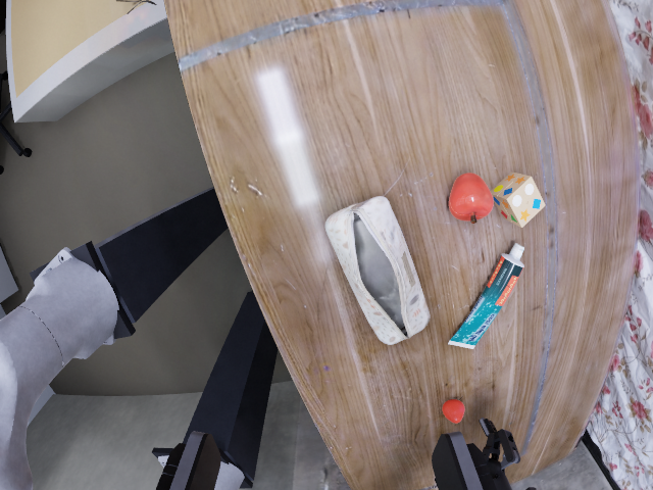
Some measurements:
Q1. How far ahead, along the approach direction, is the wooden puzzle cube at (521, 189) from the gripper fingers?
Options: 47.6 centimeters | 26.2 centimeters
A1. 26.2 centimeters

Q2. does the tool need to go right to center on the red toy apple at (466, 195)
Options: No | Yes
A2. Yes

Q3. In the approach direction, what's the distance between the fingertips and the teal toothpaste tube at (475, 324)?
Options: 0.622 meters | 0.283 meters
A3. 0.283 meters

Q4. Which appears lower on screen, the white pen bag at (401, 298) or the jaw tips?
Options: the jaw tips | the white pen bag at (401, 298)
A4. the jaw tips

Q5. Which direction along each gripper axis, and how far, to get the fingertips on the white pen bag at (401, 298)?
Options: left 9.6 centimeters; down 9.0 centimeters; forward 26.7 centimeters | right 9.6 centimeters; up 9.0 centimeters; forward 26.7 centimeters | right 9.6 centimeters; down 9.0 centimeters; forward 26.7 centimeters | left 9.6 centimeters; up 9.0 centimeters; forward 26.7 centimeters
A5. right 9.6 centimeters; down 9.0 centimeters; forward 26.7 centimeters

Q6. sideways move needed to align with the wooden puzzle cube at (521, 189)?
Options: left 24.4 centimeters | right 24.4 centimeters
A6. right 24.4 centimeters

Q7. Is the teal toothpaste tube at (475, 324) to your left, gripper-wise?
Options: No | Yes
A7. No

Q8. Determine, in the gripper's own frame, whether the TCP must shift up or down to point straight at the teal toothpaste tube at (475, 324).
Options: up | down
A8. down

